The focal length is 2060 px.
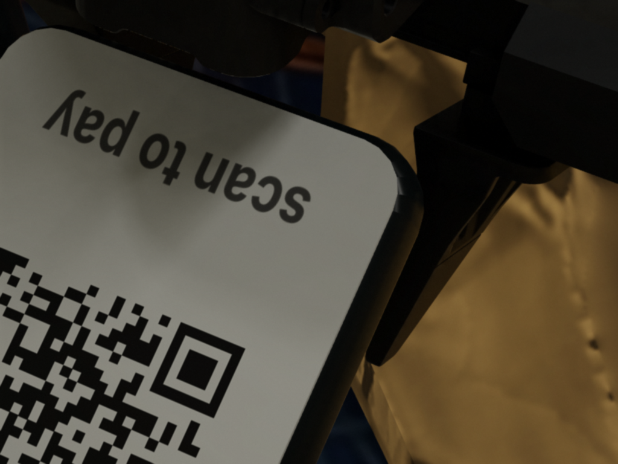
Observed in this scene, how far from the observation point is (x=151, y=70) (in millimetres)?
439

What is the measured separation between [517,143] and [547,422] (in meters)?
0.226

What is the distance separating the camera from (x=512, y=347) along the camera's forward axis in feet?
2.107

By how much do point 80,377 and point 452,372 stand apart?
0.238 metres

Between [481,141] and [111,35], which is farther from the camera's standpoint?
[111,35]

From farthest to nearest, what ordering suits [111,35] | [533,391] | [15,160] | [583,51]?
[533,391], [111,35], [15,160], [583,51]

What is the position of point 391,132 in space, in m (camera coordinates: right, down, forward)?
(0.027, -0.033, 0.683)

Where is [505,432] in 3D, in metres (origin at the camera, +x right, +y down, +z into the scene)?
(0.060, 0.061, 0.631)

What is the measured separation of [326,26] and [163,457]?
94 millimetres

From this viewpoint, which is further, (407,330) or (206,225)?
(407,330)

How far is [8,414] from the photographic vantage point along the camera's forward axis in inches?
16.74

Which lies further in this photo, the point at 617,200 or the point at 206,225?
the point at 617,200

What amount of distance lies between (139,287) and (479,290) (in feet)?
0.788

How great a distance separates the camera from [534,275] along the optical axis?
647mm

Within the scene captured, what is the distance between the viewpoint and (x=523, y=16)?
421mm

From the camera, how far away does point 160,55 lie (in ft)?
1.631

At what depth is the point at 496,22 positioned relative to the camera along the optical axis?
17.52 inches

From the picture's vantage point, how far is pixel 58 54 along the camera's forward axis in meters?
0.446

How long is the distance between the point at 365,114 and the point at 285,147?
0.267 metres

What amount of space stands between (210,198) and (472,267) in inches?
9.30

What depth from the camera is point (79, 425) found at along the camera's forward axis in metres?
0.421

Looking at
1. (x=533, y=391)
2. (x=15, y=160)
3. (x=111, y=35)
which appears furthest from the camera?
(x=533, y=391)

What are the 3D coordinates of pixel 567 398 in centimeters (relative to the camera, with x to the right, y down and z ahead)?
(8.0, 5.1, 63.6)
